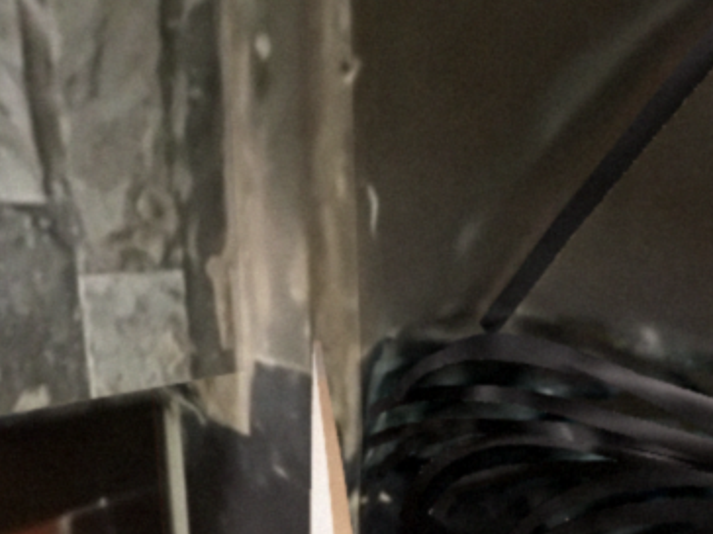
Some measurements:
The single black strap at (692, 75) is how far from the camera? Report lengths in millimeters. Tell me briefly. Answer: The range from the camera to the single black strap at (692, 75) is 223 millimeters.
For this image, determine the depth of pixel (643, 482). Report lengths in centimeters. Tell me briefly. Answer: From the viewpoint of this photo, pixel (643, 482) is 21.4 centimeters away.
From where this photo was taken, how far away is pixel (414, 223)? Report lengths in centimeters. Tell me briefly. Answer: Pixel (414, 223) sits 30.3 centimeters from the camera.
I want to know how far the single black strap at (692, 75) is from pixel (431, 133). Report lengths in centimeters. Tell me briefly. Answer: The distance of the single black strap at (692, 75) from pixel (431, 133) is about 10.5 centimeters.
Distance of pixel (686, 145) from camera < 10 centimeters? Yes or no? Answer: no
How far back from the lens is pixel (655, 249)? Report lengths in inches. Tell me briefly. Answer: Pixel (655, 249) appears at a camera distance of 9.1 inches.
